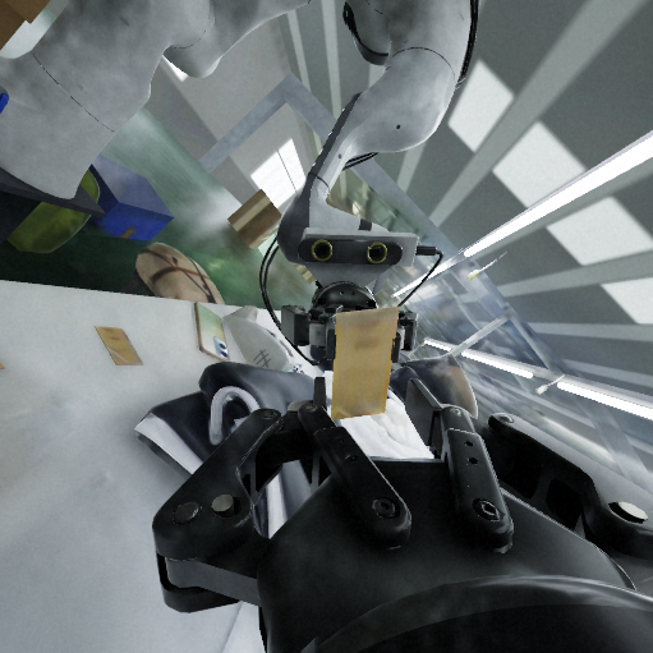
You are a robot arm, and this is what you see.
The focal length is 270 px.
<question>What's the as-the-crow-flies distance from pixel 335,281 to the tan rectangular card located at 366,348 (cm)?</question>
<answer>18.0 cm</answer>
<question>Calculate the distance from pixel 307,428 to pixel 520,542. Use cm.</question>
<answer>6.8 cm</answer>
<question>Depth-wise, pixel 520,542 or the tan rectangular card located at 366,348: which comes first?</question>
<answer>pixel 520,542</answer>
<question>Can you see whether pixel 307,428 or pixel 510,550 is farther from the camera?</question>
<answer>pixel 307,428</answer>
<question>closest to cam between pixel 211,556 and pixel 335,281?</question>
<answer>pixel 211,556</answer>
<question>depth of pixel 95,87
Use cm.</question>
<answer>38.4 cm</answer>
